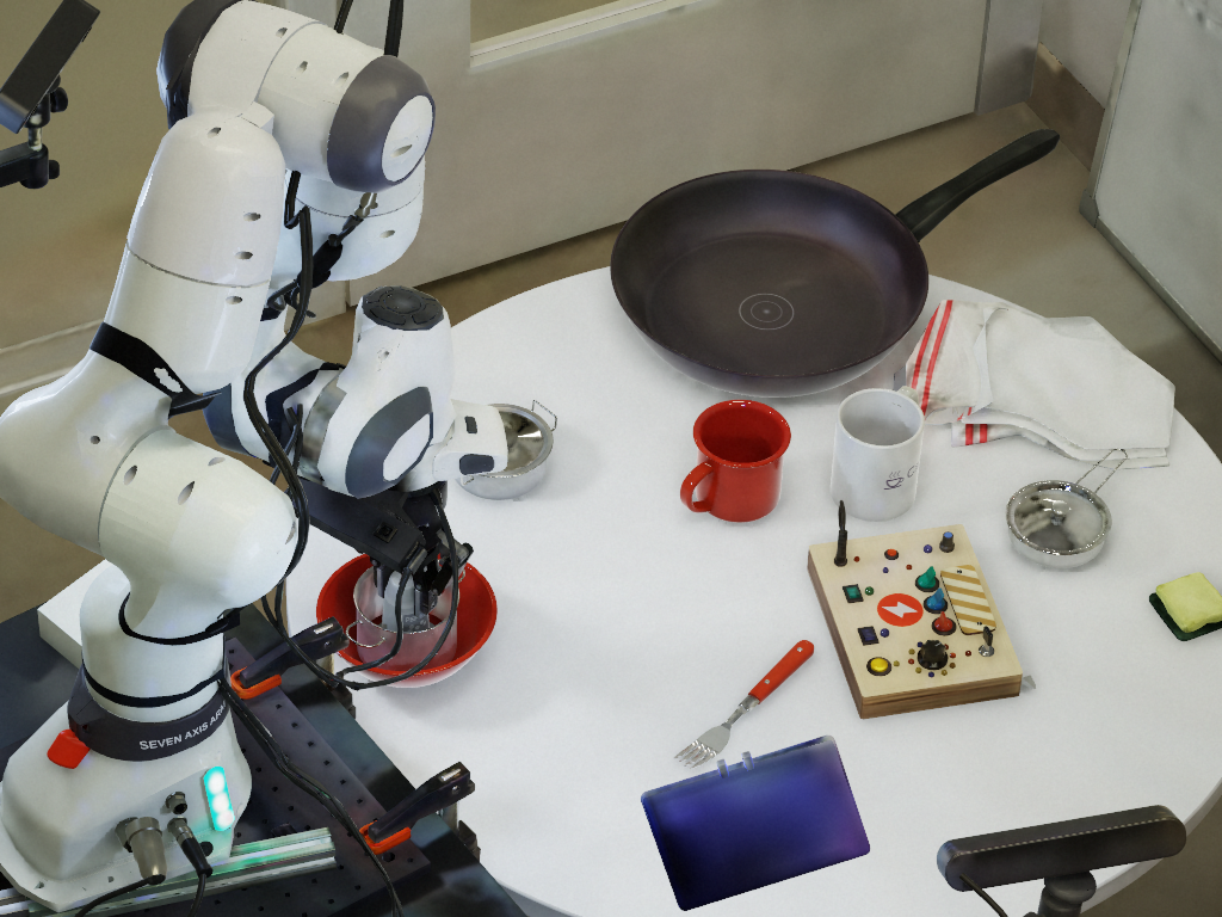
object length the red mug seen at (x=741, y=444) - 0.1 meters.
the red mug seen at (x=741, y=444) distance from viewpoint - 3.7 meters.
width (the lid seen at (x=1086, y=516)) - 0.1 meters.
